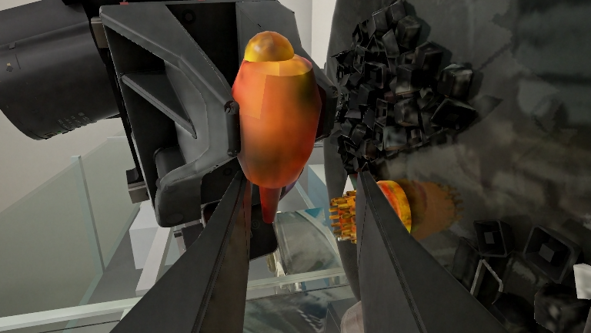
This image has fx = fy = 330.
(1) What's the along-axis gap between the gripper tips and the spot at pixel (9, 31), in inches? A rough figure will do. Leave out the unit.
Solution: 5
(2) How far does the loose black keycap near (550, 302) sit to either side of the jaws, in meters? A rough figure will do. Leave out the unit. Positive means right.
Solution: 0.10
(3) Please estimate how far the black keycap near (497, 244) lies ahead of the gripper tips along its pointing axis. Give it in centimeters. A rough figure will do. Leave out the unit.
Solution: 4
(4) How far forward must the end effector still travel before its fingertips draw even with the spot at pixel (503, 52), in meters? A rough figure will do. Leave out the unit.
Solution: 0.08
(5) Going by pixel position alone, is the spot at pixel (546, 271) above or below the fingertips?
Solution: Below.
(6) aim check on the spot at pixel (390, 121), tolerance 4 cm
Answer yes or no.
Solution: No.
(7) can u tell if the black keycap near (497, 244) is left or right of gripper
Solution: right
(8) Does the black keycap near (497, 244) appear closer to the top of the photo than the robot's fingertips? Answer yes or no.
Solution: No.
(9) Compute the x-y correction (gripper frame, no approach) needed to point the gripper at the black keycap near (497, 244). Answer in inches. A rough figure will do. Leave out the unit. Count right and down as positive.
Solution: [4, 2]
